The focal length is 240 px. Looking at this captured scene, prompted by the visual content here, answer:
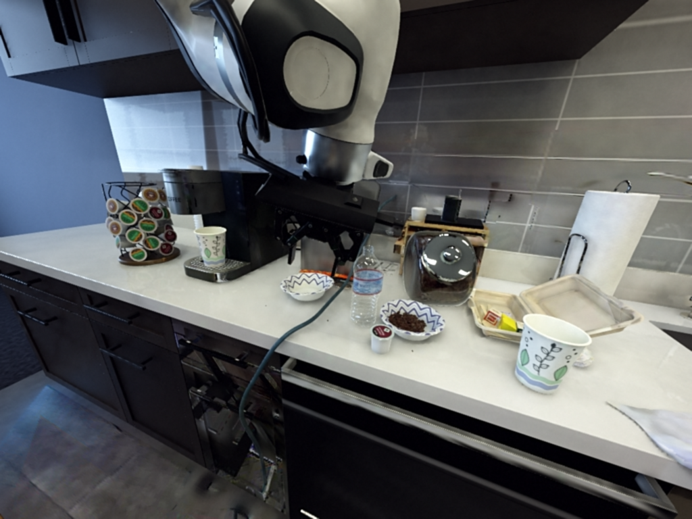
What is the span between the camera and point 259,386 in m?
0.644

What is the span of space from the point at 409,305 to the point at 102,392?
4.686ft

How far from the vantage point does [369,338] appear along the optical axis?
534 mm

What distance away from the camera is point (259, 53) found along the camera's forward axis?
0.553 ft

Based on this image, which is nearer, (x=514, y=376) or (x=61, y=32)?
(x=514, y=376)

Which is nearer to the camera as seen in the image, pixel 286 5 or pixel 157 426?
pixel 286 5

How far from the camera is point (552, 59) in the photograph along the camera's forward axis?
2.175 feet

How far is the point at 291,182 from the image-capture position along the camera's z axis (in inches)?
10.42

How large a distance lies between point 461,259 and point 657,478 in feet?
1.409

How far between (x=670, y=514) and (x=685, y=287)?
2.453ft

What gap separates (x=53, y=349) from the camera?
3.729ft

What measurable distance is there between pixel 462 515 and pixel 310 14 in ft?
2.695

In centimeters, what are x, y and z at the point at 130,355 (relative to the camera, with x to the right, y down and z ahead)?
(-78.1, 34.6, 87.2)

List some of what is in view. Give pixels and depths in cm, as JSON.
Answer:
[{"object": "clear plastic water bottle", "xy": [365, 278], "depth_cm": 52.2}, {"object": "white patterned paper cup", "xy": [204, 236], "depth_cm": 71.8}, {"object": "white paper towel roll", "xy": [622, 230], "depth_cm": 59.3}]

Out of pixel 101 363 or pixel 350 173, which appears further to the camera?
pixel 101 363

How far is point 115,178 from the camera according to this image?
149.1 centimetres

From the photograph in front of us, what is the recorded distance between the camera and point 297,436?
61.9 cm

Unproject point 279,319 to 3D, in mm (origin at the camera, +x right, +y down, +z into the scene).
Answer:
(-161, 146, 584)
